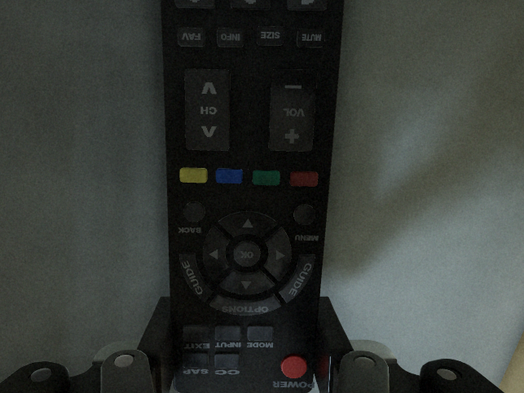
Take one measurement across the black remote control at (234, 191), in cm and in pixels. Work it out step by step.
True size ≈ 4.7 cm
Endpoints: (167, 191), (329, 191)
Size in pixels = 329 − 167 = 162 px
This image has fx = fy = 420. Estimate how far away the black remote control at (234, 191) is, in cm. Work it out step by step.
Depth = focal length × true size / size in pixels = 420 × 4.7 / 162 = 12.2 cm
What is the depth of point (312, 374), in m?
0.137
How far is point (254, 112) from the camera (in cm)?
11.4
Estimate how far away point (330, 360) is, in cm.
11.4
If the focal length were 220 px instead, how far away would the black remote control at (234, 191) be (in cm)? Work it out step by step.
Depth = focal length × true size / size in pixels = 220 × 4.7 / 162 = 6.4 cm
